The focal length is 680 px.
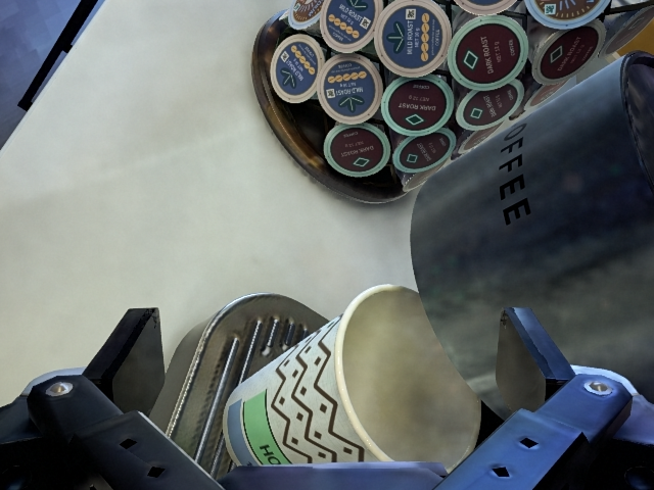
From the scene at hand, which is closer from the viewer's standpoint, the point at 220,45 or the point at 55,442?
the point at 55,442

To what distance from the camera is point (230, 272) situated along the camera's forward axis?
0.458 m

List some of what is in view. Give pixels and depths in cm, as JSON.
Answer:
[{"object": "dark roast coffee pod", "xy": [472, 60], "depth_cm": 43.1}]

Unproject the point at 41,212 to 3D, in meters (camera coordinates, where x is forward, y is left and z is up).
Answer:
(0.387, 0.164, 0.018)

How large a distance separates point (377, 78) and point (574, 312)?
301mm

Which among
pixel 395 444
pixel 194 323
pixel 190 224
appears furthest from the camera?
pixel 190 224

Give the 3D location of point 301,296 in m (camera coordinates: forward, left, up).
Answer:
(0.491, 0.018, -0.037)

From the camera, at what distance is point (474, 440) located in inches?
12.13

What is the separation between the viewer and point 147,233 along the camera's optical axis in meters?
0.428

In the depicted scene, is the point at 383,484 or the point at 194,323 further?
the point at 194,323

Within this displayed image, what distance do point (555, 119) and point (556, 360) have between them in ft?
0.358

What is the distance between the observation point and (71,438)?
0.111 m

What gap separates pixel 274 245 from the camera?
49.3 cm

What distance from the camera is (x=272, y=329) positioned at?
0.408 metres

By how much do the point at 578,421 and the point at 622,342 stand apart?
101mm

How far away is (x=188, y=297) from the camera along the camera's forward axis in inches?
16.86

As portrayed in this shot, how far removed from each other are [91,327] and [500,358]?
0.899ft

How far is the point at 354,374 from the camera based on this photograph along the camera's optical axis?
1.219 feet
